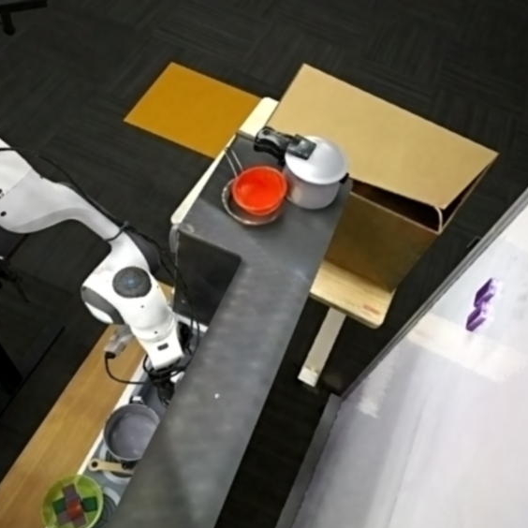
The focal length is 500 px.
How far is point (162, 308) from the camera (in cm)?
95.1
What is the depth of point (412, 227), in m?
1.401
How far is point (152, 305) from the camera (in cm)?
92.2
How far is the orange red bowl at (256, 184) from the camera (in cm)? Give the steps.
Physical size ≈ 10.7 cm
Opposite edges: (242, 207), (278, 171)
Size in pixels = sqrt((278 - 242)^2 + (207 - 171)^2) = 51 px
Depth = focal length * physical size / size in pixels = 500 * 10.7 / 51 = 104.9 cm
